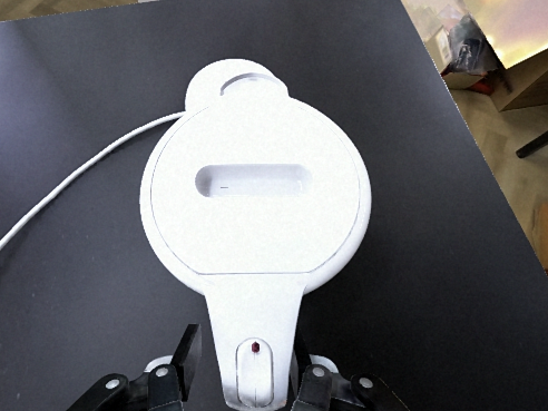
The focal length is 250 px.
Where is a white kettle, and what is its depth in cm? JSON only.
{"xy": [221, 225], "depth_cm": 12.0}
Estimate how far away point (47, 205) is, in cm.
30.3
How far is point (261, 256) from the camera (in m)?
0.117
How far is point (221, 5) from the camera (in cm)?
40.4
